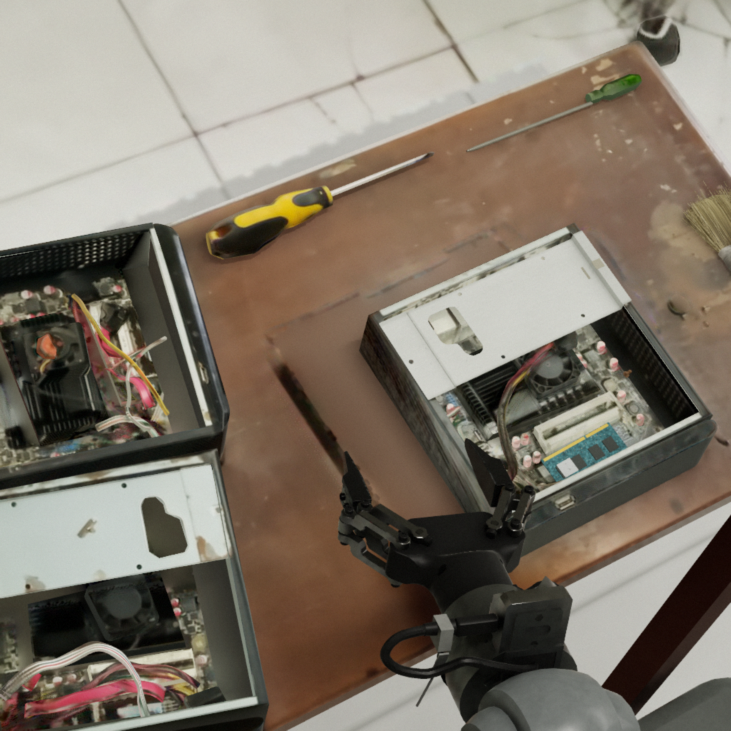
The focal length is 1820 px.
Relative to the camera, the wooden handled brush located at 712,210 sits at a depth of 1.56 m.
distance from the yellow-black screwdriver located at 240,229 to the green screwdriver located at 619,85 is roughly 0.39 m
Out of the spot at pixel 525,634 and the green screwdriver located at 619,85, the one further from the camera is the green screwdriver located at 619,85.
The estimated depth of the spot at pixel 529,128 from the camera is 1.59 m.
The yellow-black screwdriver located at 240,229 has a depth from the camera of 1.47 m.
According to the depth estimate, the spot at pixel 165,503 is 1.31 m from the camera.
